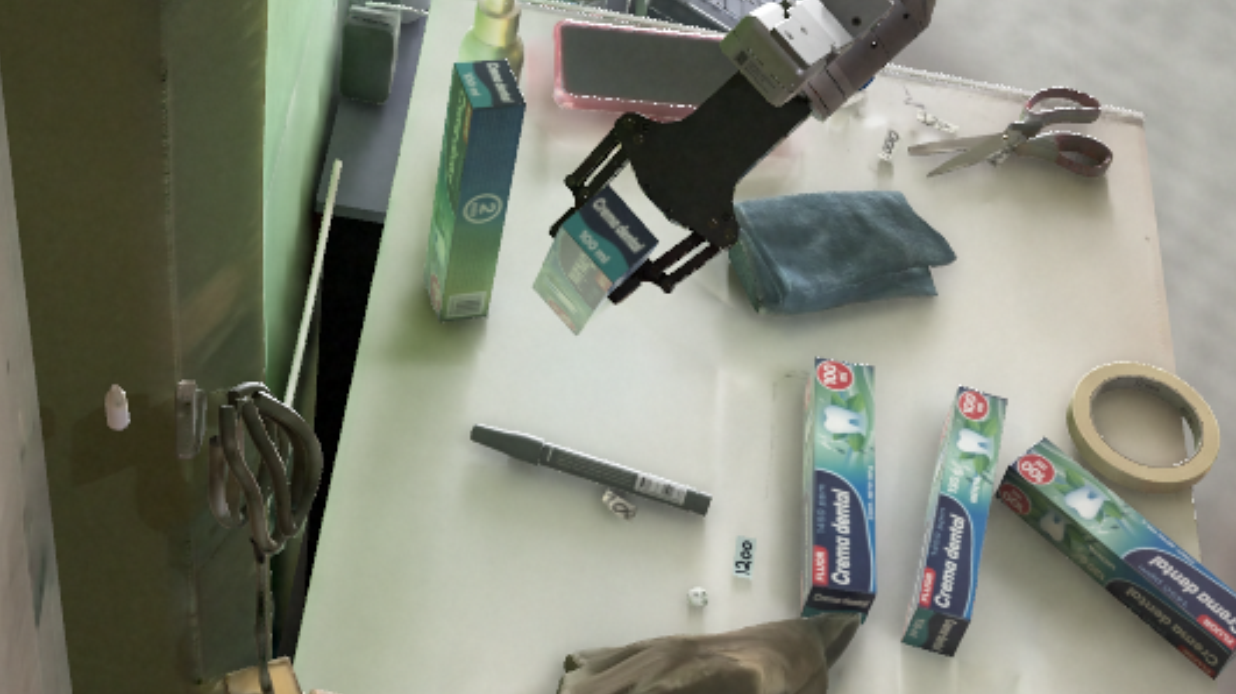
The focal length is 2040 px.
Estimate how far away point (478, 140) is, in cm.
119.1
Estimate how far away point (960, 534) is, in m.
1.245
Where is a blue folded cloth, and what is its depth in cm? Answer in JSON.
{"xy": [778, 278], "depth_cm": 136.4}
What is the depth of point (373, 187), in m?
1.736
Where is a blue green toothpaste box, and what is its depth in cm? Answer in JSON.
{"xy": [829, 438], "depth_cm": 127.8}
